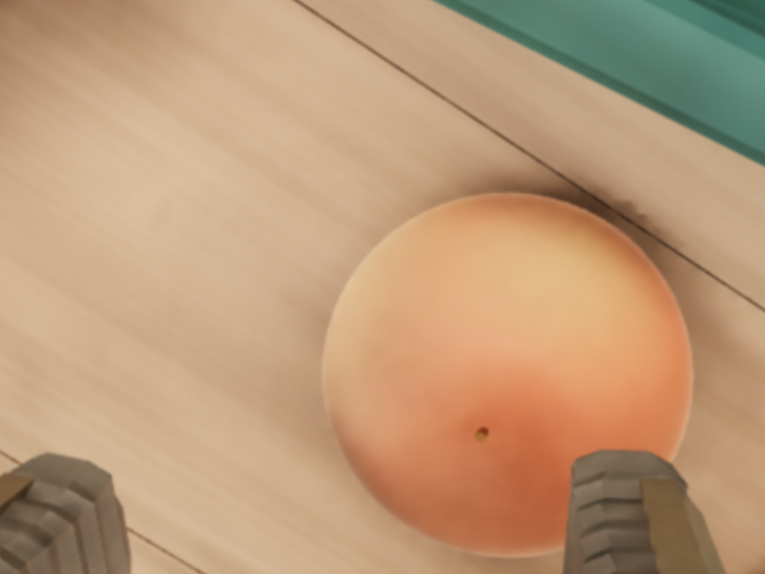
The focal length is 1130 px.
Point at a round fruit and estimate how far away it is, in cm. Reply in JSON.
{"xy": [536, 326], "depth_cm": 19.0}
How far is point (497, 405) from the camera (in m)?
0.200
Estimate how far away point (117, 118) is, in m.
0.248
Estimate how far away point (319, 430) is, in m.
0.279
